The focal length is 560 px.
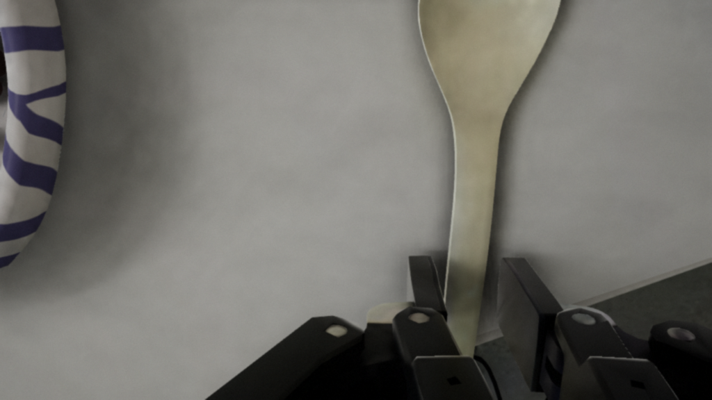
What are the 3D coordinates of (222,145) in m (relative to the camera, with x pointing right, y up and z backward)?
(-0.039, 0.016, -0.163)

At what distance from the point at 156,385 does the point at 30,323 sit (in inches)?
1.79

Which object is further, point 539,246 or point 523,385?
point 523,385

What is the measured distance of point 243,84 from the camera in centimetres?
15.7

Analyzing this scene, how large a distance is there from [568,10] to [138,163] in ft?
0.425

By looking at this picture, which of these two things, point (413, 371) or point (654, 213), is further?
point (654, 213)

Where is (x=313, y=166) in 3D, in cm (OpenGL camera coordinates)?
(-1.3, 1.0, -16.4)

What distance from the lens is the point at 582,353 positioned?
109 millimetres

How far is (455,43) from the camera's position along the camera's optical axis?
151mm

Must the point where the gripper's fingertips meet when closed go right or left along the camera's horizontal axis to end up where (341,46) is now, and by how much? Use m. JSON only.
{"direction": "left", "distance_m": 0.037}

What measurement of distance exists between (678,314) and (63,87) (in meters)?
1.307

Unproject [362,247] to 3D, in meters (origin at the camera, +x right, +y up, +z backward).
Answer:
(0.002, -0.015, -0.172)

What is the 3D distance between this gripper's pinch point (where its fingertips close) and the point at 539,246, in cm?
2.7

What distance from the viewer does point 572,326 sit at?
119 millimetres

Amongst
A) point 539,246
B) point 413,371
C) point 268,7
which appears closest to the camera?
point 413,371

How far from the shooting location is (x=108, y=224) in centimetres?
17.1

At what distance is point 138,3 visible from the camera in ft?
0.495

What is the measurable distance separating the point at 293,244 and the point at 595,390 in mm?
99

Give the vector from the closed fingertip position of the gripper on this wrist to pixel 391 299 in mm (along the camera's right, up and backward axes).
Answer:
(-21, -5, -9)

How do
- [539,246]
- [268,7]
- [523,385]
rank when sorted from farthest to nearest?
1. [523,385]
2. [539,246]
3. [268,7]

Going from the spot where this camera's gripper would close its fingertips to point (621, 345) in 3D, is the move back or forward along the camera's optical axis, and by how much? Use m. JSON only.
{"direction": "back", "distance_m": 0.057}

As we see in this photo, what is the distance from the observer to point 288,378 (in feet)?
0.333

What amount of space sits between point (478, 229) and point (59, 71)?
0.375 feet

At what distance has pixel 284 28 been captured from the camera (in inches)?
6.00

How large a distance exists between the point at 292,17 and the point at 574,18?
0.077m

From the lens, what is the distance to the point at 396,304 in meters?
0.142

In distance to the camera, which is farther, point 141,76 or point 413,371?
point 141,76
